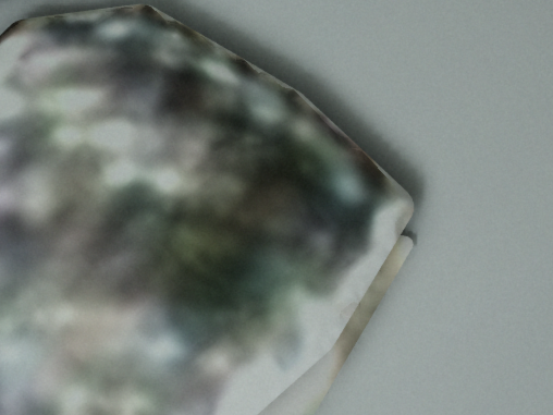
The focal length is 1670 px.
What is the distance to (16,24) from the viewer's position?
12.48 inches

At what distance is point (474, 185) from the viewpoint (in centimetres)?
31.6

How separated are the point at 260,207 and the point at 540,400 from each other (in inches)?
2.40

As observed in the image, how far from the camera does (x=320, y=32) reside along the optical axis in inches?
12.84

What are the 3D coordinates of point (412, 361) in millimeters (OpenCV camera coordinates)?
(24, 28, 303)

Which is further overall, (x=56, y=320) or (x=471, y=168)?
(x=471, y=168)

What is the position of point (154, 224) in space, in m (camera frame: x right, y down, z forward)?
(-0.022, 0.003, 0.300)

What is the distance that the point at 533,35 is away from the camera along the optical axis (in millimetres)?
329

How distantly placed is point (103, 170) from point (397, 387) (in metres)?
0.07

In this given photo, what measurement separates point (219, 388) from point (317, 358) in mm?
19

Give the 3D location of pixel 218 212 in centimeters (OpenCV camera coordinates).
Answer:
(-1.1, 0.1, 30.2)

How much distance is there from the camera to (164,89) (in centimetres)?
31.0

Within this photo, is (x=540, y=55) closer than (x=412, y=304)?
No

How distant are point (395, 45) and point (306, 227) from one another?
0.150 feet

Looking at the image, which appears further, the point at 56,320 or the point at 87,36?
the point at 87,36

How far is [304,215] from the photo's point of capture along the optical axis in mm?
304

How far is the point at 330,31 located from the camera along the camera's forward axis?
32.6 cm

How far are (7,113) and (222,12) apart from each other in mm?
48

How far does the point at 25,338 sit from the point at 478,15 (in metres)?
0.11

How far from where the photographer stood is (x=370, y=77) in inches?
12.72

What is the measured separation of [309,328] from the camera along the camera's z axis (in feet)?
0.97
